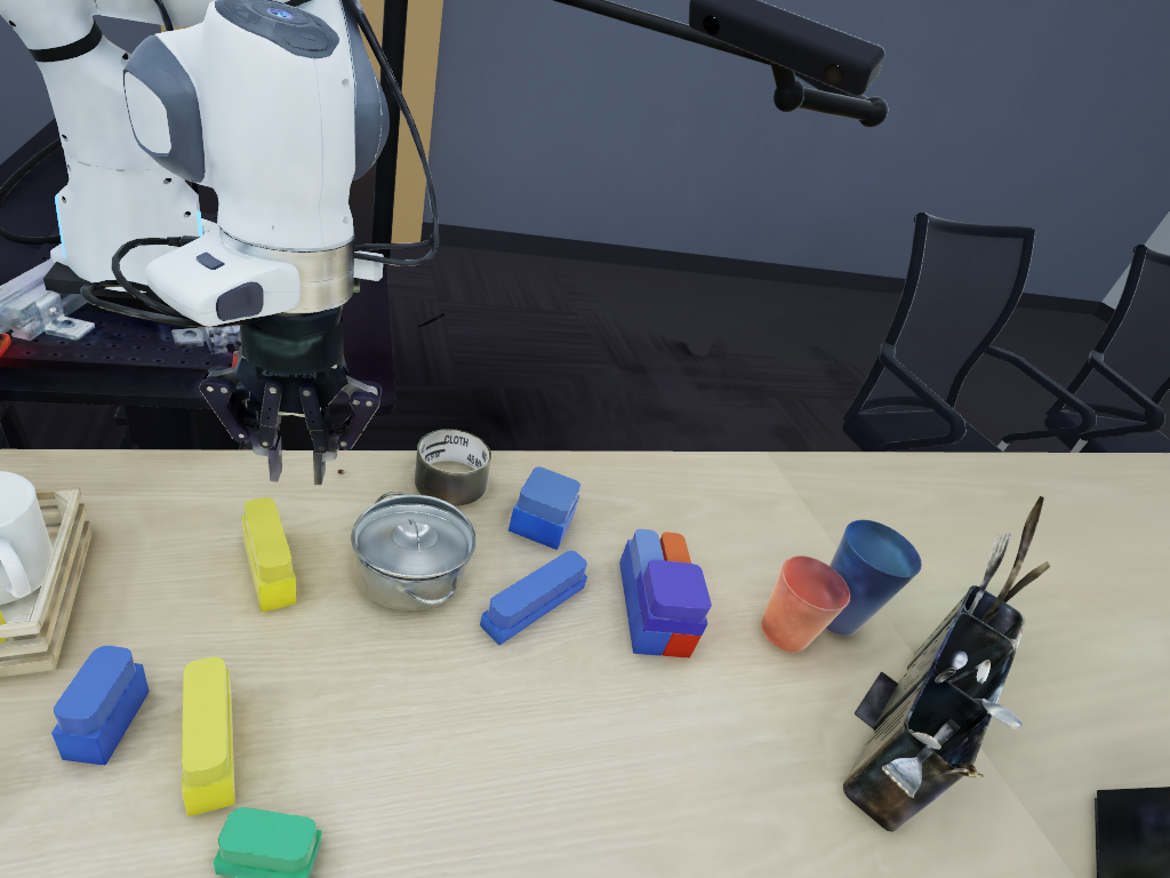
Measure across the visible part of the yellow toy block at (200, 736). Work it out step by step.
Real span ~ 3.7 cm
Edges: (181, 737), (232, 735)
Span in the image = sqrt((232 - 181)**2 + (737 - 735)**2) = 51 px
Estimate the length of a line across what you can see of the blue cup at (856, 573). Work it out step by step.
Real span ~ 7.5 cm
Edges: (835, 551), (885, 603)
Span in the image = sqrt((885 - 835)**2 + (603 - 551)**2) = 72 px
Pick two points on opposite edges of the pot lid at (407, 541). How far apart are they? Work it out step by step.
Real span ~ 12.0 cm
Edges: (351, 541), (475, 541)
Span in the image = 475 - 351 = 124 px
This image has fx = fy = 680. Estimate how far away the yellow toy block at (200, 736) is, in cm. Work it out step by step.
Distance = focal length * real span / span in the image = 680 * 3.7 / 51 = 49.3 cm
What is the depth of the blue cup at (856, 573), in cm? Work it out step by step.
Distance = focal length * real span / span in the image = 680 * 7.5 / 72 = 70.8 cm
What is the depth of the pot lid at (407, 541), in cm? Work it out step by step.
Distance = focal length * real span / span in the image = 680 * 12.0 / 124 = 65.8 cm
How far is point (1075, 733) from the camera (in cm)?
76.0
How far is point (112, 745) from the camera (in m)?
0.52
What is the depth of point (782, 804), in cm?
61.4
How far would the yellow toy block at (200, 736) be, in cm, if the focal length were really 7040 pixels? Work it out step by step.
Distance = focal length * real span / span in the image = 7040 * 3.7 / 51 = 510.7 cm
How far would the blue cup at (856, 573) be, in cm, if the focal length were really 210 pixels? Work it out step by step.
Distance = focal length * real span / span in the image = 210 * 7.5 / 72 = 21.9 cm
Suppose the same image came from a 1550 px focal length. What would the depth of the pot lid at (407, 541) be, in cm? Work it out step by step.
Distance = focal length * real span / span in the image = 1550 * 12.0 / 124 = 150.0 cm
